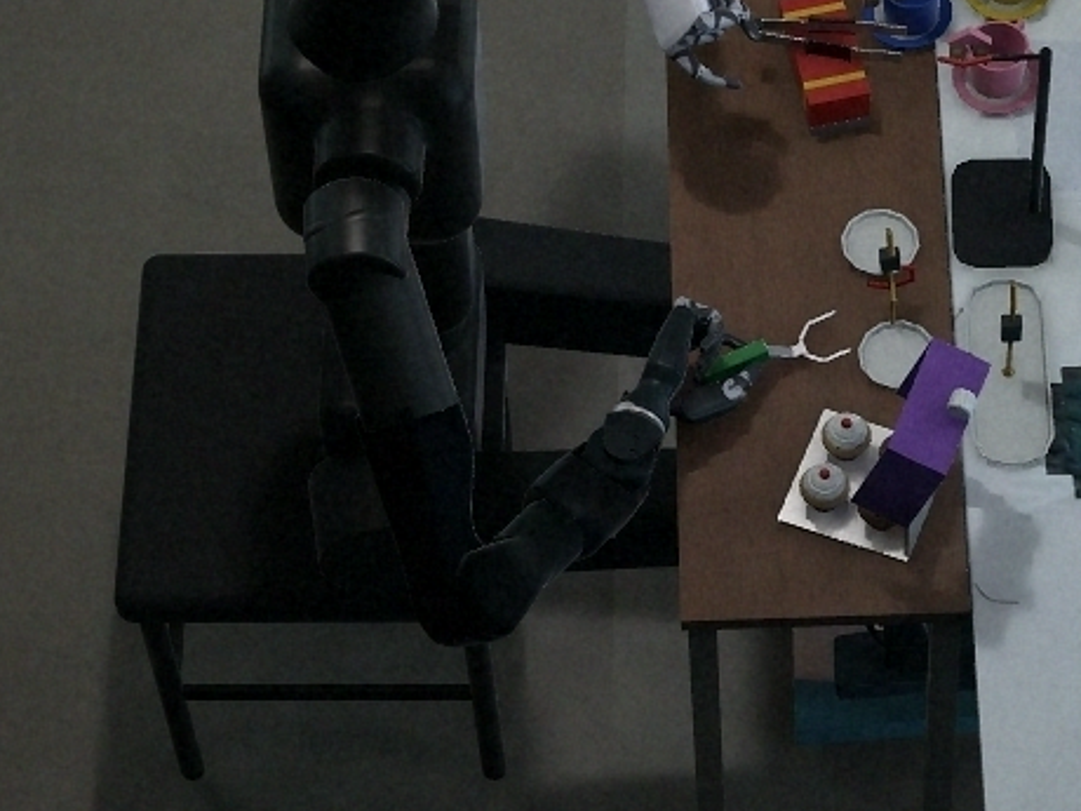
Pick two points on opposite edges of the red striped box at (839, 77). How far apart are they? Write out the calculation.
True span: about 6.9 cm
Opposite edges: (799, 89), (864, 71)
Apparent span = sqrt((864 - 799)^2 + (89 - 71)^2) = 67 px
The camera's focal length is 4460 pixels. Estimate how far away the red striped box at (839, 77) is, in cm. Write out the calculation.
Depth = focal length * true span / apparent span = 4460 * 6.9 / 67 = 459.3 cm
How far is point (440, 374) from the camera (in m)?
4.017
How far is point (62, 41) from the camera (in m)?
5.539
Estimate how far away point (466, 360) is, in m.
4.527
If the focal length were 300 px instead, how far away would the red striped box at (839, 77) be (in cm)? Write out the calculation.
Depth = focal length * true span / apparent span = 300 * 6.9 / 67 = 30.9 cm
